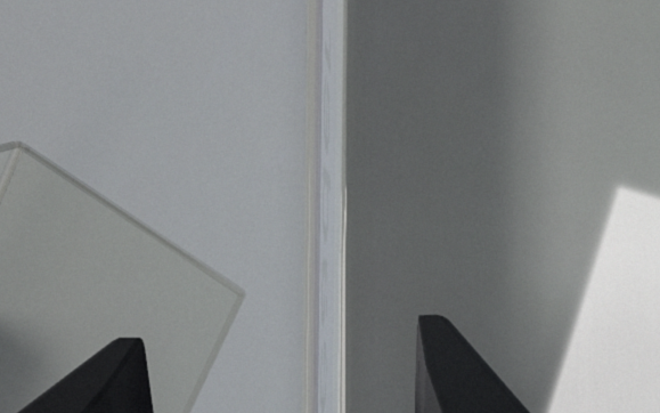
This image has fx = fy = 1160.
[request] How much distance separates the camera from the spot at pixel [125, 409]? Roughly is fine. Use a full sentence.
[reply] In this image, the depth of the spot at pixel [125, 409] is roughly 12 cm.
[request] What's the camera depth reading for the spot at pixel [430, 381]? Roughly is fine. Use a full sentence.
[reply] The spot at pixel [430, 381] has a depth from the camera of 10 cm.
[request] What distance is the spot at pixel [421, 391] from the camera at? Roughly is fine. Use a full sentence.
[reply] The spot at pixel [421, 391] appears at a camera distance of 11 cm.
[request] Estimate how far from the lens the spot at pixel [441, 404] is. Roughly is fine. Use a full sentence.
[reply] From the lens, the spot at pixel [441, 404] is about 9 cm away.
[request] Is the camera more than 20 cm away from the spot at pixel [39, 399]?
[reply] No.
